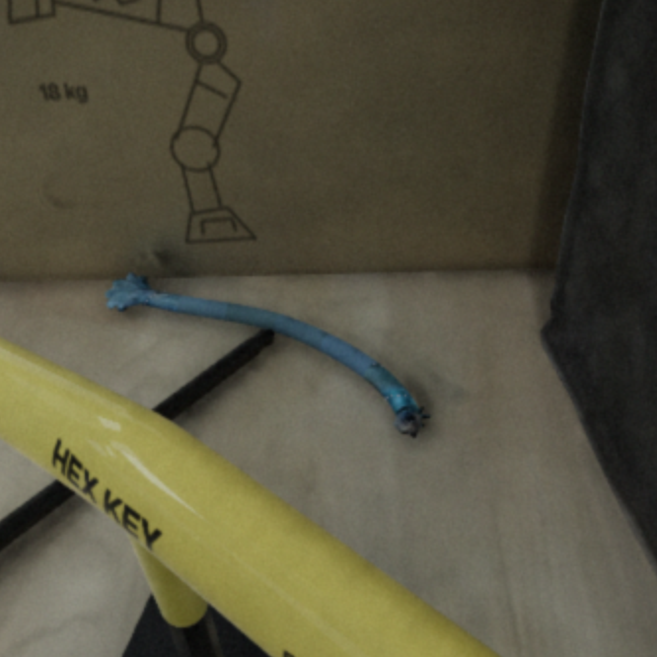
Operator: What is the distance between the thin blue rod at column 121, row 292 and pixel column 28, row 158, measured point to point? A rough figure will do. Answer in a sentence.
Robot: It comes to 11 centimeters.
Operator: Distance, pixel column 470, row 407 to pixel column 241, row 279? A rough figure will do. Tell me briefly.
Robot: roughly 19 centimeters
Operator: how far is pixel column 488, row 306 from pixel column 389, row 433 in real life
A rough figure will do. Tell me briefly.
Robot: roughly 12 centimeters
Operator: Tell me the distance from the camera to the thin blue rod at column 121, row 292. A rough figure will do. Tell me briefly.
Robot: Roughly 45 centimeters from the viewpoint.
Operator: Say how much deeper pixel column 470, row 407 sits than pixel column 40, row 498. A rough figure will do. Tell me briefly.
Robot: Around 6 centimeters, I think.
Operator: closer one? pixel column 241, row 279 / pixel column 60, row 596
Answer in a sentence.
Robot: Pixel column 60, row 596 is nearer the lens.
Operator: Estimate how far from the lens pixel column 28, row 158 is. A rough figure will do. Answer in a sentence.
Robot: Its depth is about 41 centimeters.
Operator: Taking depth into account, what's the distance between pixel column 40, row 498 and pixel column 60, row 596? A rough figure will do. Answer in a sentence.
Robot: It comes to 5 centimeters.
